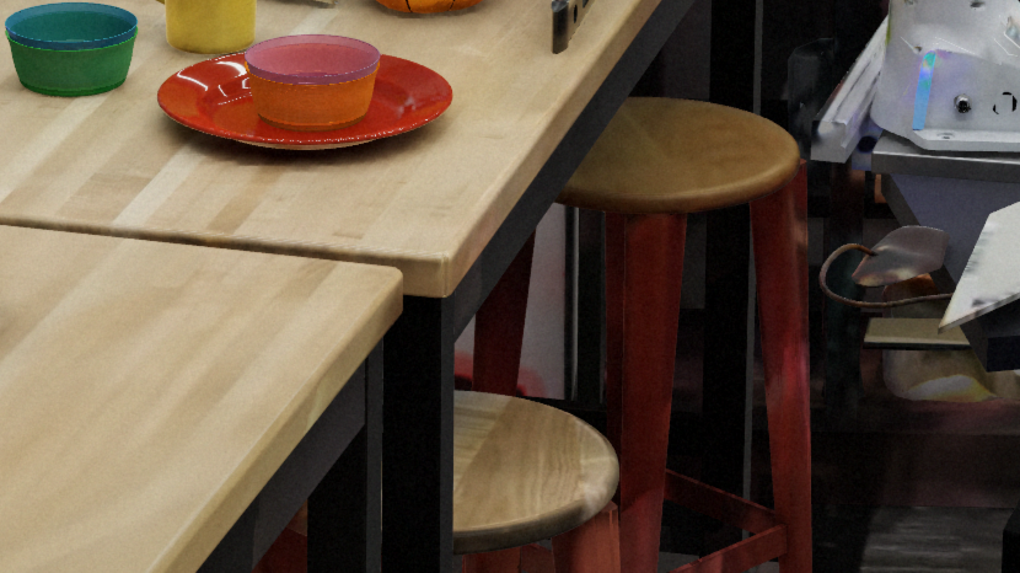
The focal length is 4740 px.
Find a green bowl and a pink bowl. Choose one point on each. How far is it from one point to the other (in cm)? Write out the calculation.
Green bowl: pixel (106, 64), depth ~ 421.0 cm
Pink bowl: pixel (290, 58), depth ~ 419.5 cm
Offset across the image ~ 16.5 cm
Depth offset = 421.0 - 419.5 = 1.5 cm
Distance = sqrt(offset across the image**2 + depth offset**2) = sqrt(16.5**2 + 1.5**2) = 16.6 cm
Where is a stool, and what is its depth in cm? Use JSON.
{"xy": [682, 159], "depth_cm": 504.8}
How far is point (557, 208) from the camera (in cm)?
576.6
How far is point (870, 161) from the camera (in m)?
4.380
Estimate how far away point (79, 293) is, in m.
3.748
